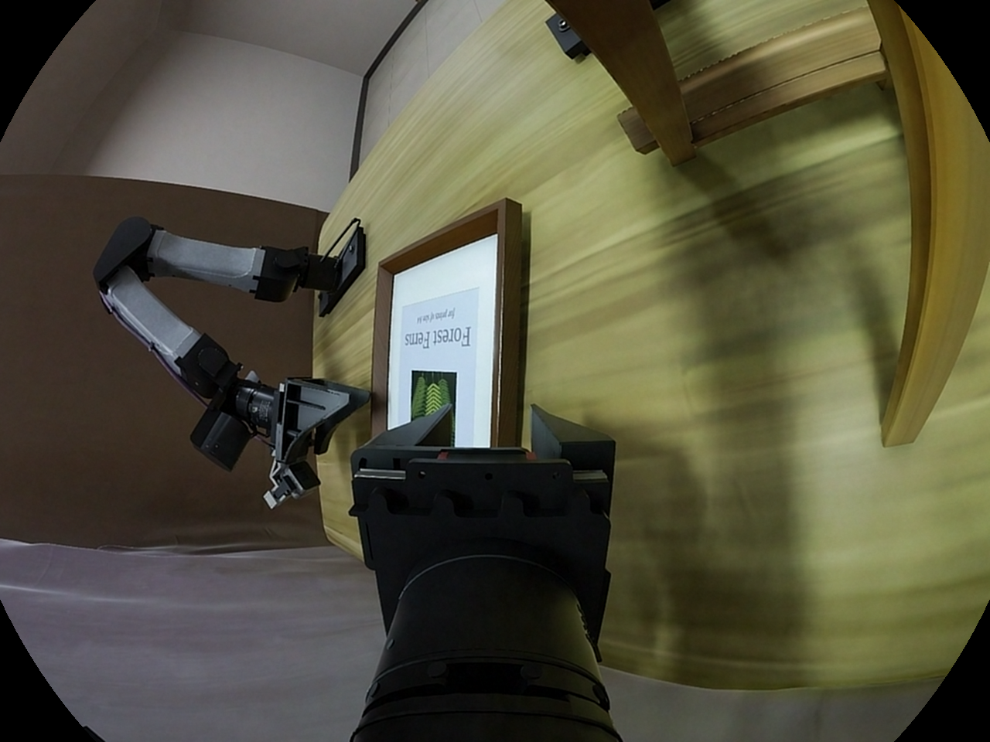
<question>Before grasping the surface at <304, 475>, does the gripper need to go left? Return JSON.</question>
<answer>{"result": true}</answer>
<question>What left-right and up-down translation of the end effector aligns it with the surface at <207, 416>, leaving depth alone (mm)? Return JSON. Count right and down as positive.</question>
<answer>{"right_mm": -366, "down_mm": 46}</answer>
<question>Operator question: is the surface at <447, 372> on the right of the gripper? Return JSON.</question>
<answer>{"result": false}</answer>
